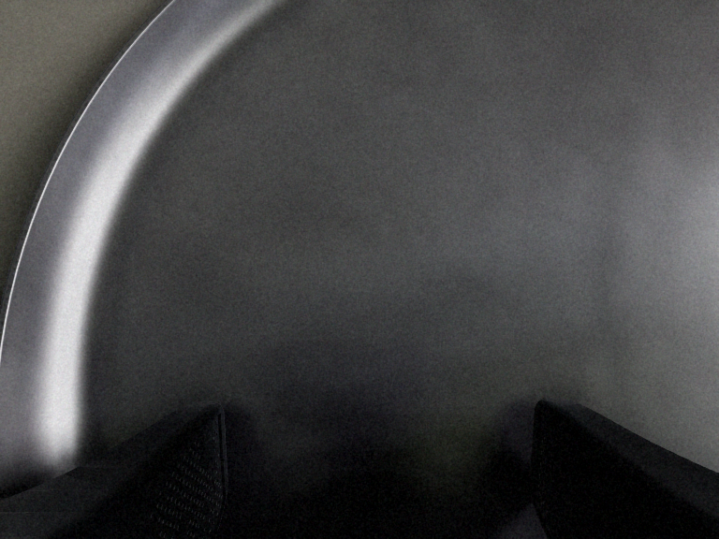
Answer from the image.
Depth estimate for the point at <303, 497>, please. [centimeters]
Maybe 11.5 centimeters.
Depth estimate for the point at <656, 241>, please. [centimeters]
Maybe 13.0 centimeters.
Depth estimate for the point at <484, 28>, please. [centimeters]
Maybe 14.6 centimeters.
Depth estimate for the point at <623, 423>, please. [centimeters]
Maybe 11.9 centimeters.
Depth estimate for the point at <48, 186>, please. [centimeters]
Maybe 11.7 centimeters.
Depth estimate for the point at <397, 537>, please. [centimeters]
Maybe 11.3 centimeters.
